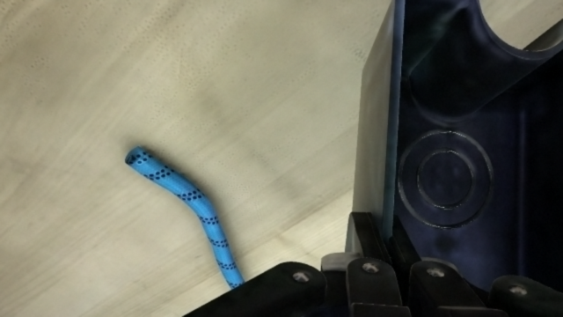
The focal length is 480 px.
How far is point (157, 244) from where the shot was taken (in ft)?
1.240

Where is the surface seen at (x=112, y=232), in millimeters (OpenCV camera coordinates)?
(-132, 58, 371)

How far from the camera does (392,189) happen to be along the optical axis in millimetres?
148

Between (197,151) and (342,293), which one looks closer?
(342,293)

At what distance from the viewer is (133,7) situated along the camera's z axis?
0.821ft

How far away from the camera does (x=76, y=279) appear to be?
0.415 metres

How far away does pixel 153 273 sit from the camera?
404 millimetres

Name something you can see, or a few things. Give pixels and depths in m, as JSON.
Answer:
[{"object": "blue rope", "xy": [234, 279], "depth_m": 0.383}]

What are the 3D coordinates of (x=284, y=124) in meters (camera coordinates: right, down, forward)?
(0.002, -0.021, 0.296)

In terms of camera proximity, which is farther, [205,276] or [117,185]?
[205,276]

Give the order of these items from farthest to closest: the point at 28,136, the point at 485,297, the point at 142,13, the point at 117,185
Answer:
the point at 117,185
the point at 28,136
the point at 142,13
the point at 485,297

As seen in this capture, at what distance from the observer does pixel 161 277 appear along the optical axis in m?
0.407

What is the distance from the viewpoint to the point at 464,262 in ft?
0.680

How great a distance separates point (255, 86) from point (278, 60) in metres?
0.022

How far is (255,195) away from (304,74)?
0.104 meters

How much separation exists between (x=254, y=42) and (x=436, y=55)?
107 millimetres

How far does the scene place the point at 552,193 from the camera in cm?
20.0

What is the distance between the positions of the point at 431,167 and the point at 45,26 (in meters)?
0.215
